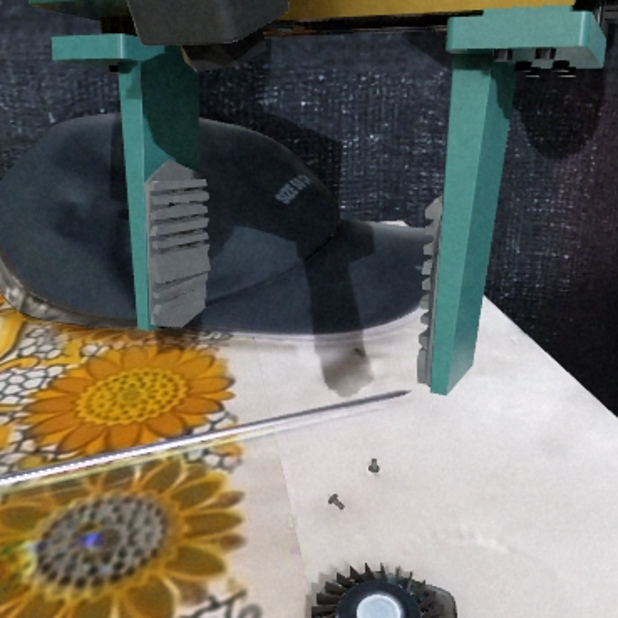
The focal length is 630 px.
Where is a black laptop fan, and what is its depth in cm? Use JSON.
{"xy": [394, 615], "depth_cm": 15.0}
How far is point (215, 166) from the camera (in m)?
0.342
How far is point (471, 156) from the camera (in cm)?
13.5
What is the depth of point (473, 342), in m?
0.162
